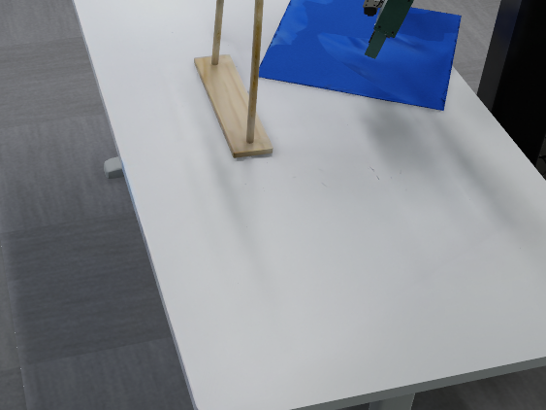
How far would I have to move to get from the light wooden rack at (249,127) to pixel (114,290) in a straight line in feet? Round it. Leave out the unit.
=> 3
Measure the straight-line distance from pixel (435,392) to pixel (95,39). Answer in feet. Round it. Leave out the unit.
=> 4
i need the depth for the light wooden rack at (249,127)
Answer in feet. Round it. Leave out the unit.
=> 6
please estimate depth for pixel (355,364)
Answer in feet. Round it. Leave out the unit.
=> 5
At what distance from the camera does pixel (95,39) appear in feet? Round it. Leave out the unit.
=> 7
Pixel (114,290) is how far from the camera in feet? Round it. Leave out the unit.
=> 8
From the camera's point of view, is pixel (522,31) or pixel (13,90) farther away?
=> pixel (13,90)
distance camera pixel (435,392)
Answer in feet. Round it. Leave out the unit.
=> 8
